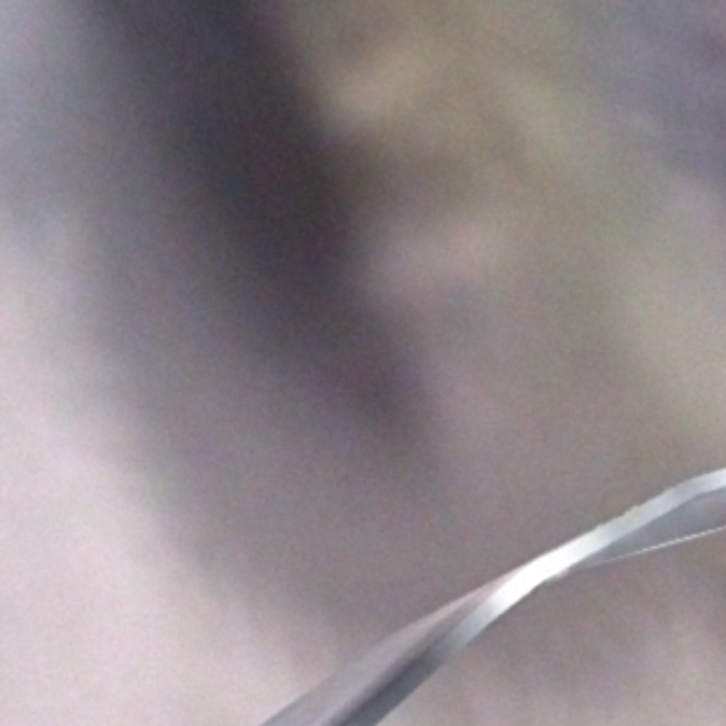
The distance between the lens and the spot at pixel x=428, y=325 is 21 centimetres.
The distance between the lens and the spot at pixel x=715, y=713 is 20 centimetres.
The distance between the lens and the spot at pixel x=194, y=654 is 22 centimetres.
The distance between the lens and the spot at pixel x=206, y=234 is 22 centimetres.
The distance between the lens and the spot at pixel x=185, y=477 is 22 centimetres.
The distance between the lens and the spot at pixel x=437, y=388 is 21 centimetres.
